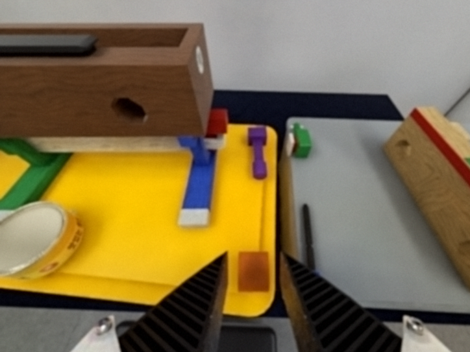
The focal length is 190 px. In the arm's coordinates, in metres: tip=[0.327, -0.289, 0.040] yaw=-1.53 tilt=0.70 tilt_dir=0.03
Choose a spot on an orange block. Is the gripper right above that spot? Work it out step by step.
Orange block: at (256, 264)
Where the gripper would land: (253, 269)
Offset right in the image ≈ 0.003 m
Offset up in the image ≈ 0.004 m
Image right, in the arm's axes = (cos(yaw), sin(yaw)) = (cos(-1.53), sin(-1.53)) = (0.041, -0.999)
Image up, in the arm's axes = (-sin(yaw), cos(yaw)) = (0.999, 0.041)
Move = offset right * image right + offset up * image up = 0.003 * (0.041, -0.999) + 0.004 * (0.999, 0.041) = (0.004, -0.003) m
Target = tip + move = (0.327, -0.289) + (0.004, -0.003) = (0.331, -0.292) m
Length of the move = sqrt(0.004^2 + (-0.003)^2) = 0.005 m
Lined up (within 0.02 m)? 0.005 < 0.02, so yes
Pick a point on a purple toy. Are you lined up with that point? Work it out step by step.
Purple toy: at (258, 135)
Where the gripper would land: (253, 269)
Offset right in the image ≈ 0.010 m
Offset up in the image ≈ 0.186 m
Image right, in the arm's axes = (cos(yaw), sin(yaw)) = (cos(-1.53), sin(-1.53)) = (0.041, -0.999)
Image up, in the arm's axes = (-sin(yaw), cos(yaw)) = (0.999, 0.041)
Move = offset right * image right + offset up * image up = 0.010 * (0.041, -0.999) + 0.186 * (0.999, 0.041) = (0.186, -0.002) m
Target = tip + move = (0.327, -0.289) + (0.186, -0.002) = (0.513, -0.291) m
Length of the move = sqrt(0.186^2 + (-0.002)^2) = 0.186 m
Lined up (within 0.02 m)? 0.186 >= 0.02, so no
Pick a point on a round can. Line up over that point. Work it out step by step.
Round can: at (47, 229)
Where the gripper would land: (253, 269)
Offset right in the image ≈ -0.210 m
Offset up in the image ≈ 0.040 m
Image right, in the arm's axes = (cos(yaw), sin(yaw)) = (cos(-1.53), sin(-1.53)) = (0.041, -0.999)
Image up, in the arm's axes = (-sin(yaw), cos(yaw)) = (0.999, 0.041)
Move = offset right * image right + offset up * image up = -0.210 * (0.041, -0.999) + 0.040 * (0.999, 0.041) = (0.031, 0.211) m
Target = tip + move = (0.327, -0.289) + (0.031, 0.211) = (0.358, -0.078) m
Length of the move = sqrt(0.031^2 + 0.211^2) = 0.213 m
Lined up already (within 0.02 m)? 0.213 >= 0.02, so no
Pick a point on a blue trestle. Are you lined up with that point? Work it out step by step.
Blue trestle: at (203, 194)
Where the gripper would land: (253, 269)
Offset right in the image ≈ -0.059 m
Offset up in the image ≈ 0.087 m
Image right, in the arm's axes = (cos(yaw), sin(yaw)) = (cos(-1.53), sin(-1.53)) = (0.041, -0.999)
Image up, in the arm's axes = (-sin(yaw), cos(yaw)) = (0.999, 0.041)
Move = offset right * image right + offset up * image up = -0.059 * (0.041, -0.999) + 0.087 * (0.999, 0.041) = (0.084, 0.063) m
Target = tip + move = (0.327, -0.289) + (0.084, 0.063) = (0.411, -0.226) m
Length of the move = sqrt(0.084^2 + 0.063^2) = 0.105 m
Lined up (within 0.02 m)? 0.105 >= 0.02, so no
